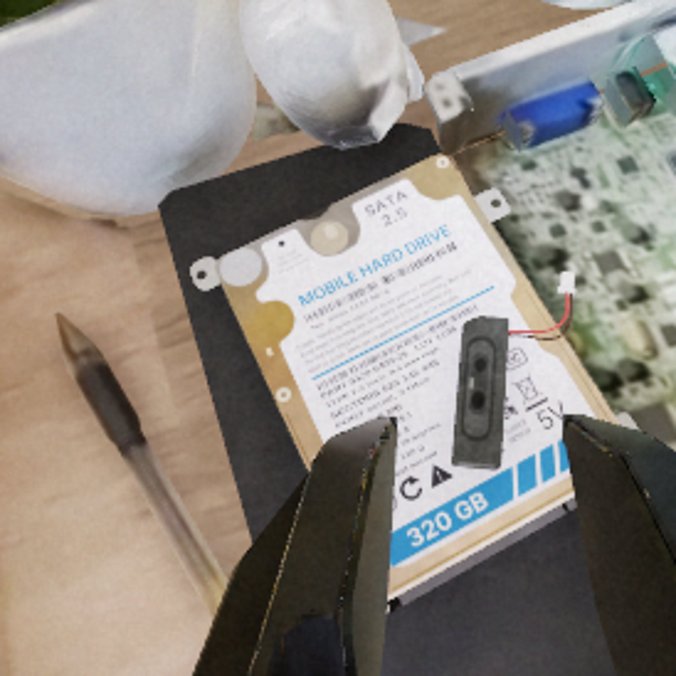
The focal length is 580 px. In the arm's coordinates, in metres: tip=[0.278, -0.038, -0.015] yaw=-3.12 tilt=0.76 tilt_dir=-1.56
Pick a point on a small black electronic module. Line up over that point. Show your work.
Small black electronic module: at (479, 400)
Going straight down, the gripper lands at: (471, 444)
Gap right in the image ≈ 0.002 m
Gap up in the image ≈ 0.010 m
Image right, in the arm's axes = (cos(yaw), sin(yaw)) = (cos(-3.12), sin(-3.12)) = (-1.000, -0.022)
Image up, in the arm's axes = (-sin(yaw), cos(yaw)) = (0.022, -1.000)
Move = gap right × image right + gap up × image up = 0.002 × (-1.000, -0.022) + 0.010 × (0.022, -1.000) = (-0.002, -0.010) m
New position = tip + move = (0.278, -0.038) + (-0.002, -0.010) = (0.276, -0.048) m
Length of the move = √((-0.002)² + (-0.010)²) = 0.010 m
Lined up to begin with (within 0.02 m)? 0.010 < 0.02, so yes
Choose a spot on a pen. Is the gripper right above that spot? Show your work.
Pen: at (82, 366)
Going straight down, the gripper lands at: (471, 444)
Gap right in the image ≈ -0.114 m
Gap up in the image ≈ 0.028 m
Image right, in the arm's axes = (cos(yaw), sin(yaw)) = (cos(-3.12), sin(-3.12)) = (-1.000, -0.022)
Image up, in the arm's axes = (-sin(yaw), cos(yaw)) = (0.022, -1.000)
Move = gap right × image right + gap up × image up = -0.114 × (-1.000, -0.022) + 0.028 × (0.022, -1.000) = (0.115, -0.025) m
New position = tip + move = (0.278, -0.038) + (0.115, -0.025) = (0.393, -0.063) m
Length of the move = √(0.115² + (-0.025)²) = 0.118 m
Lined up (within 0.02 m)? 0.118 ≥ 0.02, so no
